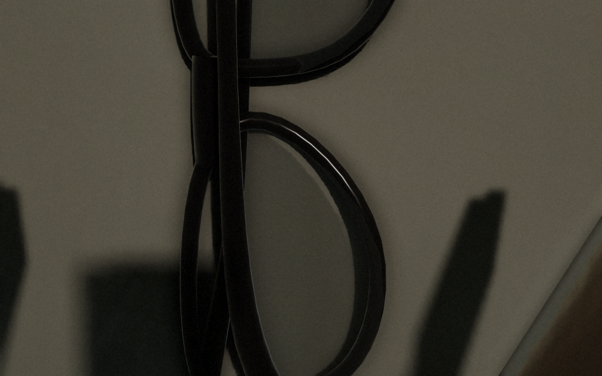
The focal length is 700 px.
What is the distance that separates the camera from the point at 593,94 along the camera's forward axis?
0.450 ft

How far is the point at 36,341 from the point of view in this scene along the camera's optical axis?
0.159 m

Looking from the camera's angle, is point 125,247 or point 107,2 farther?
point 125,247

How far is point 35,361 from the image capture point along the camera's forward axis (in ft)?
0.529

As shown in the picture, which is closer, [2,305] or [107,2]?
[107,2]

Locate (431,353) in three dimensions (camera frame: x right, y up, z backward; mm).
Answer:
(30, -38, -161)

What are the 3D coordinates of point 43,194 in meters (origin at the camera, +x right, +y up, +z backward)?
(-0.053, -0.001, -0.145)

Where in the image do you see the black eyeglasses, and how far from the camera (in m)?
(274,279), 0.148 m

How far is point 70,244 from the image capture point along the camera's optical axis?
0.490ft

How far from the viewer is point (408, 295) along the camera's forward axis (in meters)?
0.155

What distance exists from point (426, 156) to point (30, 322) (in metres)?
0.095

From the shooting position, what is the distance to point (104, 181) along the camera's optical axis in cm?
14.4

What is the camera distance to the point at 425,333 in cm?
15.9

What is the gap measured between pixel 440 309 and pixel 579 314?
2.9cm

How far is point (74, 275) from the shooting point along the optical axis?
153mm

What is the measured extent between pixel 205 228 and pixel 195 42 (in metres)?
0.041

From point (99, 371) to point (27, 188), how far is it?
4.7 centimetres
